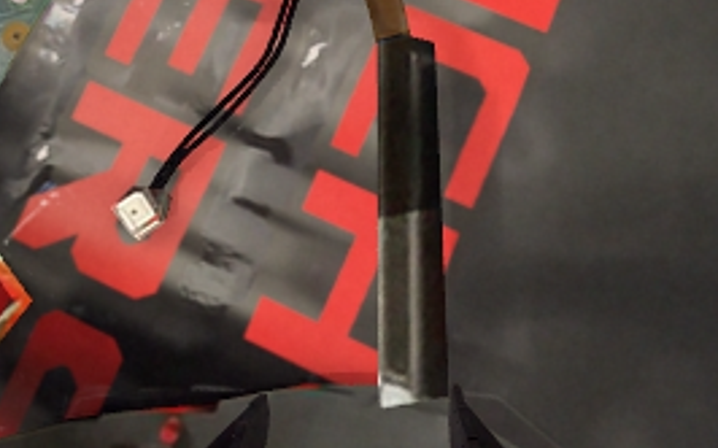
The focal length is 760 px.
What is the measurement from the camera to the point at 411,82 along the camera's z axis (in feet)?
0.562

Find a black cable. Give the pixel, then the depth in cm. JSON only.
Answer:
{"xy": [130, 206], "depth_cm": 23.8}

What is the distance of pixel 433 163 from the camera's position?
0.551 ft

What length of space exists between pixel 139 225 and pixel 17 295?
44 mm

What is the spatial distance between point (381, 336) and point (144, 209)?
106mm

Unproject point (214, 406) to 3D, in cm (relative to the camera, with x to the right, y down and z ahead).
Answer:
(-4.1, 5.3, 21.6)

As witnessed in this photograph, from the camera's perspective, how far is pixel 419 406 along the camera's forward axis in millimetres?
211

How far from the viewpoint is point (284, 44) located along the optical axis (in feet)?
0.816

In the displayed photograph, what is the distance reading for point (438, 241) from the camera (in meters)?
0.165

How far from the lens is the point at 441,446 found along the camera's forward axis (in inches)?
8.31

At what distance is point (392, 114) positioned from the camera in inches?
6.73

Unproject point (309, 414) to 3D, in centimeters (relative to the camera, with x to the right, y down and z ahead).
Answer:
(-1.4, 5.4, 21.2)

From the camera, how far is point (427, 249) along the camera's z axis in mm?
165

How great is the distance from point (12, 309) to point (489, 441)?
0.178 m

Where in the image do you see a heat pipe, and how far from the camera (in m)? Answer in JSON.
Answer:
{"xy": [403, 273], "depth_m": 0.165}
